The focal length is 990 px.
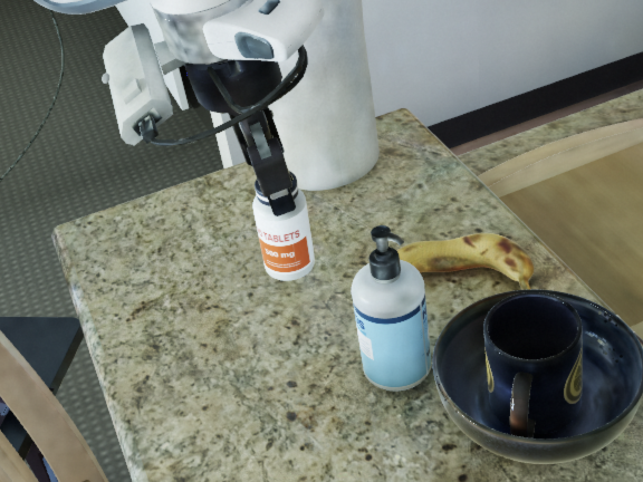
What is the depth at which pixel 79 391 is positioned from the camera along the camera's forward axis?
2390 millimetres

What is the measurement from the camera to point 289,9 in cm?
75.6

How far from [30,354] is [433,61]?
1.703 m

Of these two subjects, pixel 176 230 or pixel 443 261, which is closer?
pixel 443 261

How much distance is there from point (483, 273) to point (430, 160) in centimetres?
23.0

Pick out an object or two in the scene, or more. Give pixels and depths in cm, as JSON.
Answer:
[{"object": "dark navy mug", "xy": [524, 386], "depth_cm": 80.9}, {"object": "white pill bottle", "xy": [286, 244], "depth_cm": 93.6}, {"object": "pump bottle", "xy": [383, 359], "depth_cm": 92.1}]

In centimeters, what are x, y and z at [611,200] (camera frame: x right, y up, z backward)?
(37.4, 5.3, -126.3)

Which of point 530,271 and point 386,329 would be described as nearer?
point 386,329

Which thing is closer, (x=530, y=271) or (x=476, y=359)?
(x=476, y=359)

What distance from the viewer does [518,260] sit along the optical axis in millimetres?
1031

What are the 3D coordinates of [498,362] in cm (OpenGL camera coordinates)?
(15.1, -10.3, -83.6)

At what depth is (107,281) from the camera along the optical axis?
1.145 meters

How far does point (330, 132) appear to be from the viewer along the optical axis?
3.858ft

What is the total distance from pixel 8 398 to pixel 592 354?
0.639 m

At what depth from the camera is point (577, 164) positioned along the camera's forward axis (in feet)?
4.372

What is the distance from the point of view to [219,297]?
43.19 inches

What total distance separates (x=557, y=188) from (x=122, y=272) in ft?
1.881

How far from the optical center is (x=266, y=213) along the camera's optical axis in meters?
0.916
